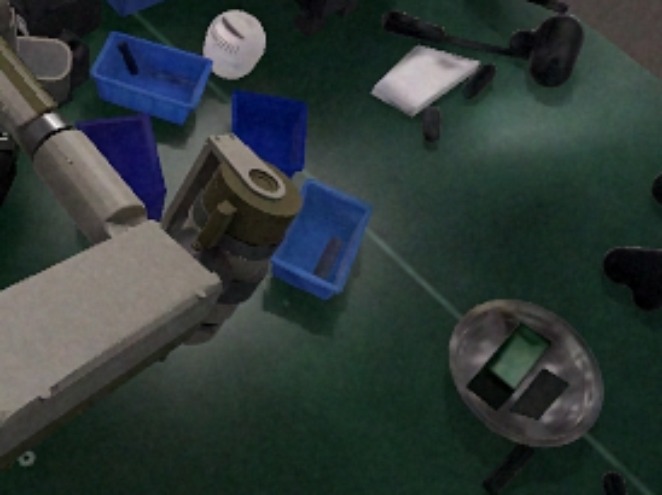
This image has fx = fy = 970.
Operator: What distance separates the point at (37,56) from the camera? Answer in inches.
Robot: around 40.0 inches
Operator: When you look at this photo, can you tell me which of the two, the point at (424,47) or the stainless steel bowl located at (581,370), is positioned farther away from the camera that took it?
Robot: the point at (424,47)
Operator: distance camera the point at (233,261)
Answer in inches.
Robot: around 26.6 inches
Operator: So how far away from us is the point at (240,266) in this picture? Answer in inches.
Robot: around 26.9 inches
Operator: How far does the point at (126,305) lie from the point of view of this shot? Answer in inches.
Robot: around 22.3 inches
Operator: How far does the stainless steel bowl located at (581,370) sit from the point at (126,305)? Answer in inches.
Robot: around 30.8 inches
